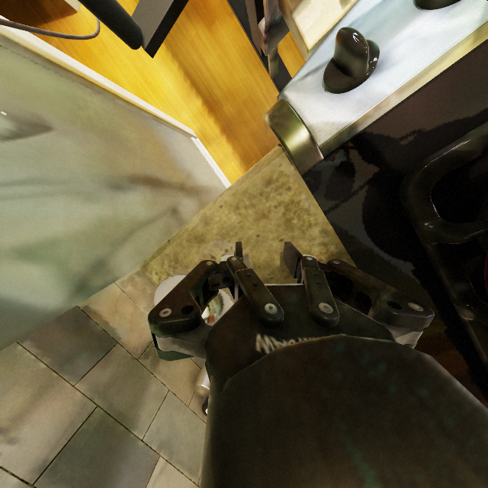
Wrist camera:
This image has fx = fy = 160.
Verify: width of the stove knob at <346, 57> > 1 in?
yes
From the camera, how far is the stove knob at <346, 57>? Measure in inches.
Maybe 5.6 in.
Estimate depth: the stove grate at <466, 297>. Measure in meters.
Around 0.164 m.
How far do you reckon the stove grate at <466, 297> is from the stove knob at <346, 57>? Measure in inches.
Estimated: 10.3 in.
